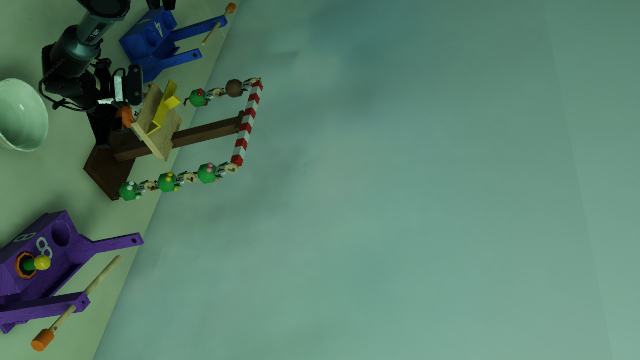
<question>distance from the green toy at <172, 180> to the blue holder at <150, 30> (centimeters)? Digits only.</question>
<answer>48</answer>
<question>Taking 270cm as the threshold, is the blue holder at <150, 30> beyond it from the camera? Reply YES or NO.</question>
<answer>NO</answer>
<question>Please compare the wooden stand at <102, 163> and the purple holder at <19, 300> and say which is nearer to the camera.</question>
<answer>purple holder</answer>
